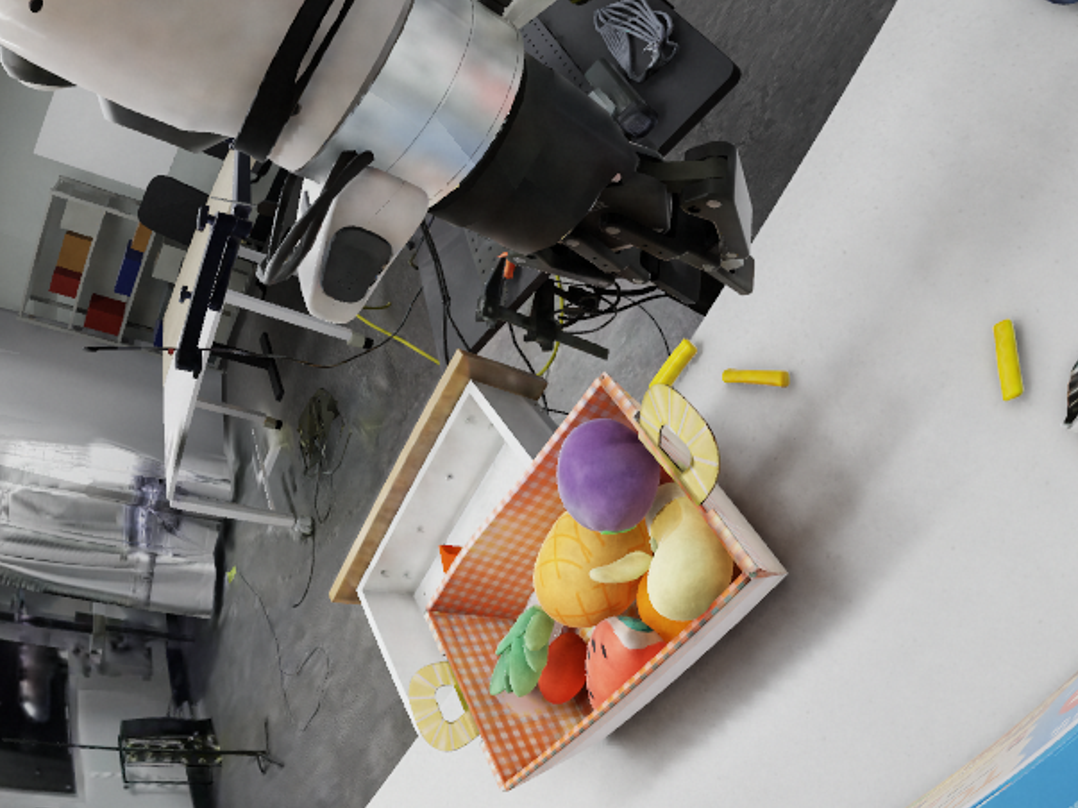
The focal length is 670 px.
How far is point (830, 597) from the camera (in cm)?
39.8
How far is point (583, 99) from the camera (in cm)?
23.8
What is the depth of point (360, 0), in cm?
16.7
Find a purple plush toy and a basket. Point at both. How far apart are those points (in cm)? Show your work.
Purple plush toy: at (590, 469), depth ≈ 41.6 cm
Basket: at (485, 567), depth ≈ 53.6 cm
Difference across the image ≈ 12.0 cm
Depth difference = 53.6 − 41.6 = 12.0 cm
Total distance = √(difference across the image² + depth difference²) = √(12.0² + 12.0²) = 17.0 cm
